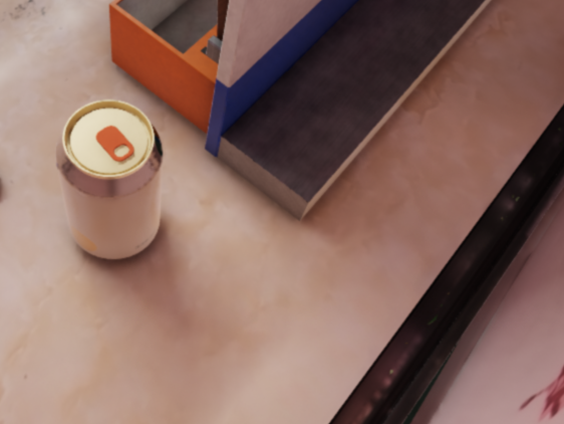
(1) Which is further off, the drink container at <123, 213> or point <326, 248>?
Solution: That would be point <326, 248>.
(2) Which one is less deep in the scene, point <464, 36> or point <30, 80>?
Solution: Point <30, 80> sits closer.
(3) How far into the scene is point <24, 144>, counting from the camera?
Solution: 0.542 m or so.
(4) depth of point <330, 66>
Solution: The camera is 0.584 m from point <330, 66>.
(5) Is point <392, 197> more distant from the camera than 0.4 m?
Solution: Yes
